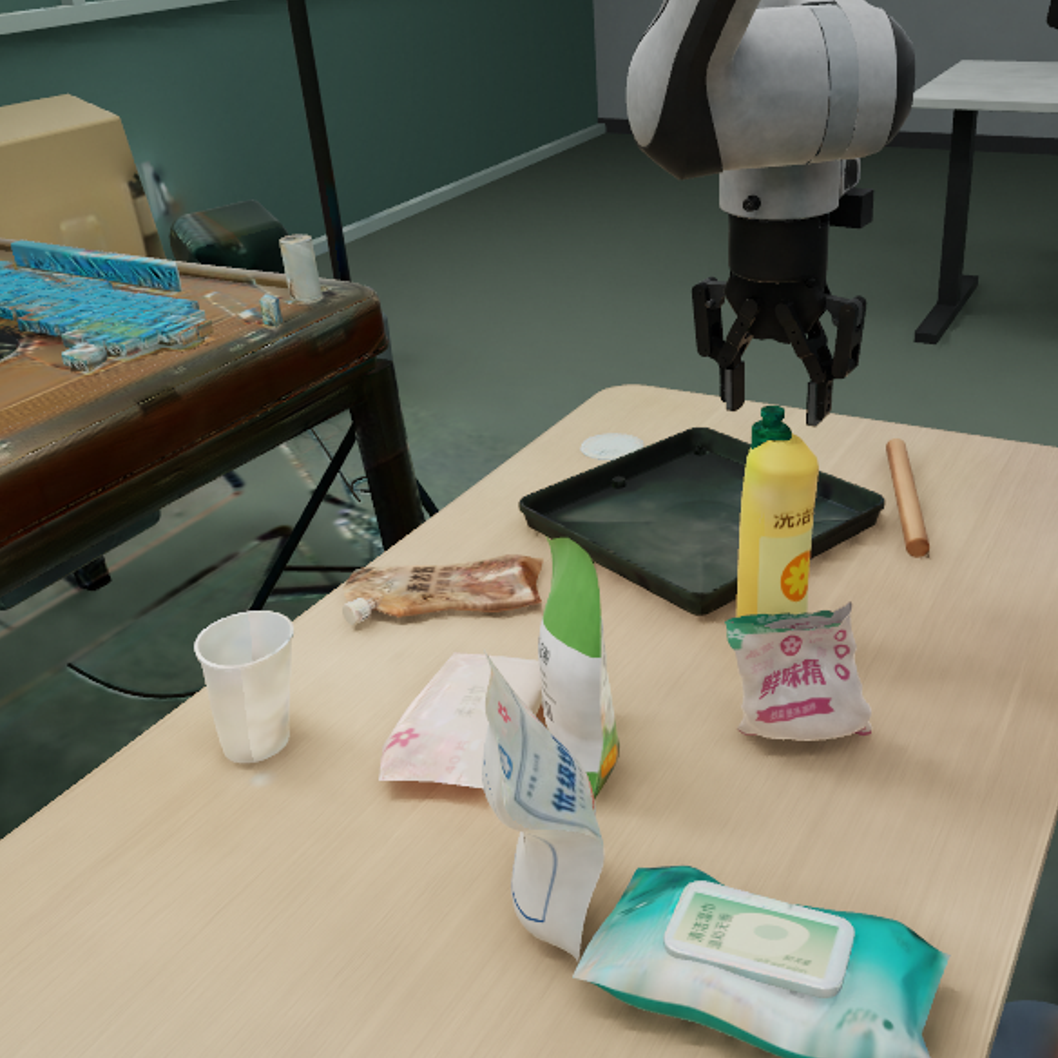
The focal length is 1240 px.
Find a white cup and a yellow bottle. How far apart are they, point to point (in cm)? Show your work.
White cup: pixel (238, 700), depth ≈ 95.6 cm
Yellow bottle: pixel (769, 591), depth ≈ 104.3 cm
Gap in the image plane ≈ 42.9 cm
Depth gap = 104.3 − 95.6 = 8.7 cm
Distance = √(gap in the image plane² + depth gap²) = √(42.9² + 8.7²) = 43.8 cm
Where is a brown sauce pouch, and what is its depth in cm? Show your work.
Location: (446, 586)
Opposite edges: (346, 597), (535, 580)
Apparent size = √((535 − 346)² + (597 − 580)²) = 190 px
True size ≈ 18.4 cm
Depth = focal length × true size ÷ apparent size = 1240 × 18.4 ÷ 190 = 120.1 cm
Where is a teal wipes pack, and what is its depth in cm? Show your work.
Location: (750, 970)
Opposite edges: (599, 927), (928, 1013)
Apparent size = √((928 − 599)² + (1013 − 927)²) = 340 px
True size ≈ 20.3 cm
Depth = focal length × true size ÷ apparent size = 1240 × 20.3 ÷ 340 = 74.0 cm
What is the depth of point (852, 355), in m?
0.950
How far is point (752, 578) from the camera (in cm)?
104.6
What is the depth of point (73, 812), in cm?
94.7
